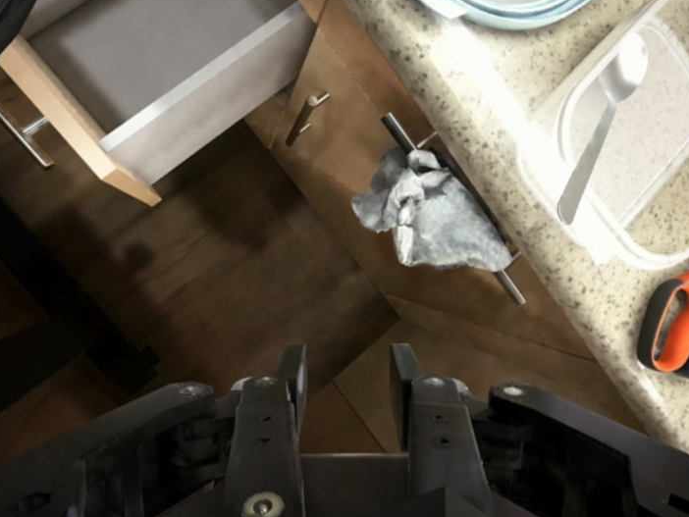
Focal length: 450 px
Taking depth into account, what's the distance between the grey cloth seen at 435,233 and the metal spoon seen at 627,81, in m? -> 0.175 m
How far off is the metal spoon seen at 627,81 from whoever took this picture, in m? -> 0.324 m
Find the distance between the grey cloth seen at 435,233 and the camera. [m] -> 0.392 m
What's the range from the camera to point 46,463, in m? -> 0.080 m
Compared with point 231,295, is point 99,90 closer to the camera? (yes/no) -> yes
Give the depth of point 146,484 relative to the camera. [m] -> 0.104 m
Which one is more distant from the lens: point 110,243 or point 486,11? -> point 110,243
